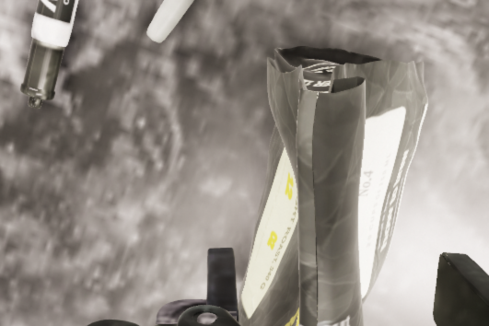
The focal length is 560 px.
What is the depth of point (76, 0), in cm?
25.3
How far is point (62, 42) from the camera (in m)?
0.256
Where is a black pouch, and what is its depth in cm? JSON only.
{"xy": [344, 204], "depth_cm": 15.4}
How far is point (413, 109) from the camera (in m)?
0.223
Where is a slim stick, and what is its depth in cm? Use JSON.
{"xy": [164, 19], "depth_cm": 25.2}
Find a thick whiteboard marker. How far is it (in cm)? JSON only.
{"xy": [48, 23], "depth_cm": 24.9}
